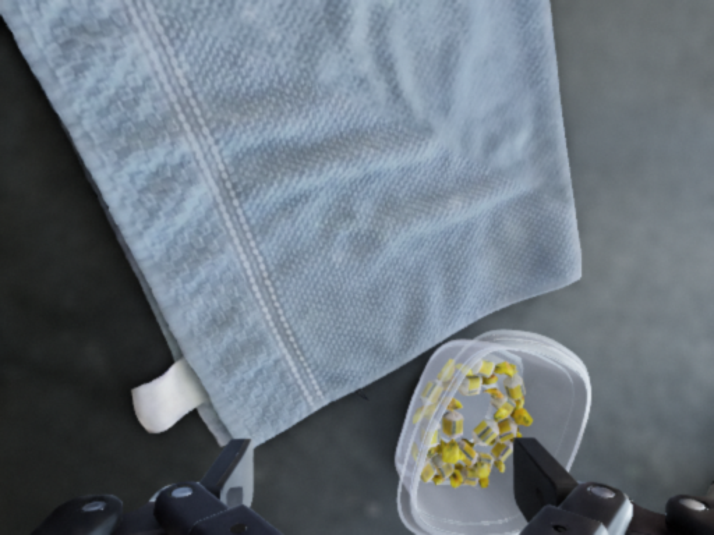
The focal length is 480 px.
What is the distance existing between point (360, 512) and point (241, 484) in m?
0.297

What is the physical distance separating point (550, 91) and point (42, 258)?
1.206 feet

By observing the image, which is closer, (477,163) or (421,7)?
(421,7)

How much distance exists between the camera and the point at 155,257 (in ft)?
0.900

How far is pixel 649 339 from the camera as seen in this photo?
529 mm

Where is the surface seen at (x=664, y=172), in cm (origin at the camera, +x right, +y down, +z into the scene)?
(30.7, -9.5, 47.5)

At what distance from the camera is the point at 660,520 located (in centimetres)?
11.1

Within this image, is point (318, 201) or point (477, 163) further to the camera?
point (477, 163)

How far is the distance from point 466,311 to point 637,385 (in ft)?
0.953

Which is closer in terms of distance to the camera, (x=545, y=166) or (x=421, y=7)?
(x=421, y=7)

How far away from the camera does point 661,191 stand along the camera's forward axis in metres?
0.480

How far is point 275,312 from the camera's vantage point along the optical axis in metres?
0.317

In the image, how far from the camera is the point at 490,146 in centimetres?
36.4

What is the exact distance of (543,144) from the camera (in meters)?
0.385

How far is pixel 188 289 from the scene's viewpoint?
28.7 cm

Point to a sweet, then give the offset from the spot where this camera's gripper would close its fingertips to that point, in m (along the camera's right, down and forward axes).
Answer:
[469, 453], offset (0.090, 0.098, 0.247)

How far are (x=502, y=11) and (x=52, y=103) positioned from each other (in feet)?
0.971

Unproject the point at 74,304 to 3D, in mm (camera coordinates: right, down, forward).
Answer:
(-160, 21, 270)
